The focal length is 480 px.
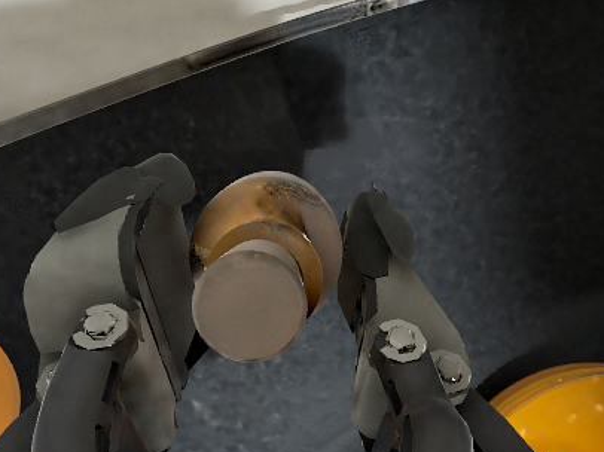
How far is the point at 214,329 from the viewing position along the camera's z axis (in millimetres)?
62

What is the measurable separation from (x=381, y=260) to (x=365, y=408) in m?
0.032

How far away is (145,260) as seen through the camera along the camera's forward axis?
90mm

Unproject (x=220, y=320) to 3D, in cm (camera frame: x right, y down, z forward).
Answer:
(-1.1, 1.2, 6.2)

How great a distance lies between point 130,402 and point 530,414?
15.4cm

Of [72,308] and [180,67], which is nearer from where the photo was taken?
[72,308]

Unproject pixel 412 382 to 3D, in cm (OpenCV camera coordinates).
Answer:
(1.8, 2.5, 7.7)

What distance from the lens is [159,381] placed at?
96 millimetres

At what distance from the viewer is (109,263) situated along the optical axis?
0.083 meters

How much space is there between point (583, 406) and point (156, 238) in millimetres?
172

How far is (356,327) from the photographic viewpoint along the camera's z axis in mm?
118

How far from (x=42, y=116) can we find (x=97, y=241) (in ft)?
0.185

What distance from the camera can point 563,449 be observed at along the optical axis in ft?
0.596

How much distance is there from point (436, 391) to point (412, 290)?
0.031m

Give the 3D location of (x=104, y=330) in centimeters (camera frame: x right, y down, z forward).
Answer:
(-3.1, 1.7, 7.5)

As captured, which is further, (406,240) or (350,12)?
(350,12)

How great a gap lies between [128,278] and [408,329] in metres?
0.051

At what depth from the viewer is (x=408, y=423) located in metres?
0.071

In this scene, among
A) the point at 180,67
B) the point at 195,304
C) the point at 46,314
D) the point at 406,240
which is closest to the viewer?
the point at 195,304

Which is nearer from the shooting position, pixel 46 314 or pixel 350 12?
pixel 46 314

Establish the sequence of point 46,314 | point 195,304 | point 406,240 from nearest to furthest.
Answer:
1. point 195,304
2. point 46,314
3. point 406,240

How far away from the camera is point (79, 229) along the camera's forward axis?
0.085m

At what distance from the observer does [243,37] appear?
0.138m
